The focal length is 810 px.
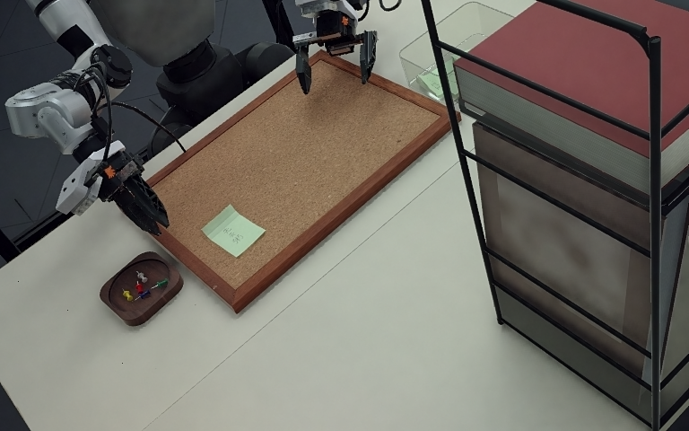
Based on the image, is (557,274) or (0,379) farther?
(0,379)

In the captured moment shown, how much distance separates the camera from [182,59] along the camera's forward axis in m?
1.360

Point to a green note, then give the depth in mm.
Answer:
[231, 225], 1051 mm

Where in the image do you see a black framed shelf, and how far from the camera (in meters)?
(524,101), 0.559 meters

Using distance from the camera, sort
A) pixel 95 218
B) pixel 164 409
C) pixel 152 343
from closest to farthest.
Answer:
pixel 164 409, pixel 152 343, pixel 95 218

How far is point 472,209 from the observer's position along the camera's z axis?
0.728 meters

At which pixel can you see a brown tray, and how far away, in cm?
(123, 279), 104.3 cm

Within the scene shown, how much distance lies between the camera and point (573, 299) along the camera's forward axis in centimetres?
71.0

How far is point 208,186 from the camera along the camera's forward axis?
1.120m

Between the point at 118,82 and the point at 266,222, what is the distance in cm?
28.5

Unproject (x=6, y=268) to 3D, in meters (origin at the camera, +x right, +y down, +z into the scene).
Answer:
(-0.476, 0.074, 1.140)

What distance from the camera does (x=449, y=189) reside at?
3.313 feet

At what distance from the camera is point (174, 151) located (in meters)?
1.220

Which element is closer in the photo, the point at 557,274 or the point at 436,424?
the point at 557,274

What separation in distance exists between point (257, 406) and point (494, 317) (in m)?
0.272

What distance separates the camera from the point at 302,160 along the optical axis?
1.104 meters

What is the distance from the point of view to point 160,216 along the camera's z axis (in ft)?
3.302

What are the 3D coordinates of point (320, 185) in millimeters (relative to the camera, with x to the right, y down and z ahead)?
(-31, -39, 1060)

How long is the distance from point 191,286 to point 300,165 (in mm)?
221

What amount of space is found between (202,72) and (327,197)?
466mm
